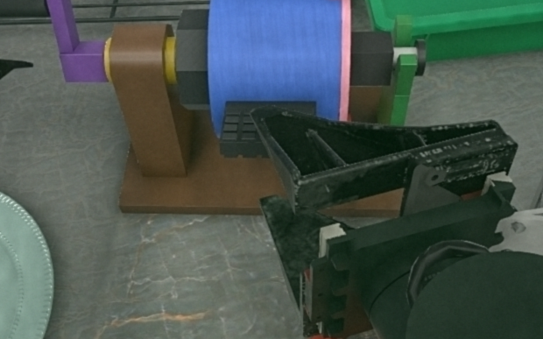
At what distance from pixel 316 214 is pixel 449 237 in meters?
0.106

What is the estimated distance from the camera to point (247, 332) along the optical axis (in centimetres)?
43.8

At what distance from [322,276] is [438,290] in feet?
0.330

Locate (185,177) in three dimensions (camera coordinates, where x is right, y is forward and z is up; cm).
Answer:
(-6.9, 49.4, -0.6)

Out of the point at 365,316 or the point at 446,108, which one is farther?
the point at 446,108

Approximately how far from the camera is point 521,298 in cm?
17.7

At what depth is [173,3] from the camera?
0.594 meters

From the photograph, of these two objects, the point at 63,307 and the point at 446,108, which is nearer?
the point at 63,307

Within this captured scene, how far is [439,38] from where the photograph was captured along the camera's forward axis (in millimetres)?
539

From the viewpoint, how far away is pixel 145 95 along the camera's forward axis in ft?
1.391

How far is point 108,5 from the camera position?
596mm

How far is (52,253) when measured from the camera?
477 millimetres

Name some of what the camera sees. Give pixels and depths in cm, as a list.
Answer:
- drum lid (372, 67): 41.3 cm

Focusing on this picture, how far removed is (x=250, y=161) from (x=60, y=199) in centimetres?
16.0

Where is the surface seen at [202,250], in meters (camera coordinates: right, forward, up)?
(-0.053, 0.474, -0.062)

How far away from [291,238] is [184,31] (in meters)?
0.150

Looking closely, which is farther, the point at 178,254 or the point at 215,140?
the point at 215,140

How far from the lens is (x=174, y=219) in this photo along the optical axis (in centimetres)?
49.0
